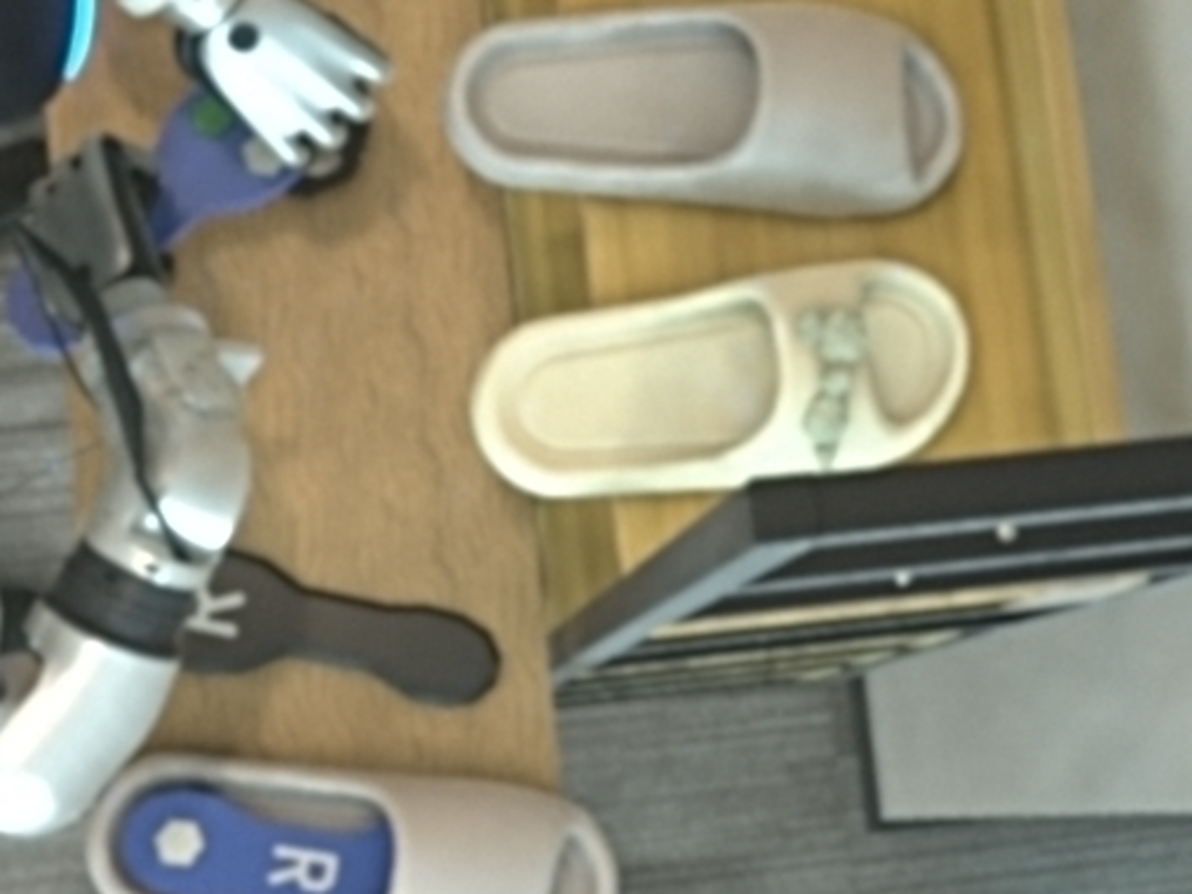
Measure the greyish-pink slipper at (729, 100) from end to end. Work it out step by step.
Real size ≈ 26.9 cm
Edge pixels: (446, 74), (961, 123)
Size in the image = √((961 - 446)² + (123 - 74)²) = 517 px
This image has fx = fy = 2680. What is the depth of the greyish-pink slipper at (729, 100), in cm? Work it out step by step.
Distance = focal length × real size / size in the image = 2680 × 26.9 / 517 = 139.4 cm
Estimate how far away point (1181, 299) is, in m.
1.365
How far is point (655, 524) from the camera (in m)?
1.359
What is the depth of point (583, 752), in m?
2.181
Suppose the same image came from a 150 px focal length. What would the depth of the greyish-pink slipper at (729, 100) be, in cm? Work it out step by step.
Distance = focal length × real size / size in the image = 150 × 26.9 / 517 = 7.8 cm
